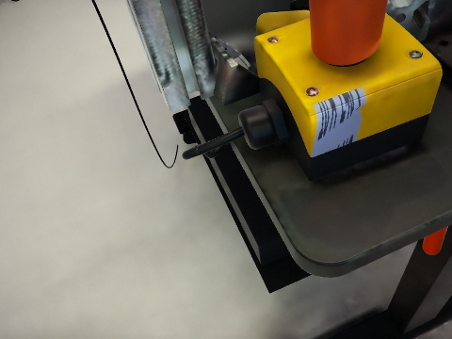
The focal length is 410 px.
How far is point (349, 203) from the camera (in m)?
0.23
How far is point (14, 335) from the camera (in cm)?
98.2
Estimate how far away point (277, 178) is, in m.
0.24
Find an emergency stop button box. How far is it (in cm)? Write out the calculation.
Position in the image: (331, 95)
Edge pixels: (238, 118), (424, 47)
Apparent size = √((424 - 238)² + (118 - 47)²) = 199 px
True size ≈ 10.3 cm
Depth = focal length × true size / apparent size = 410 × 10.3 / 199 = 21.2 cm
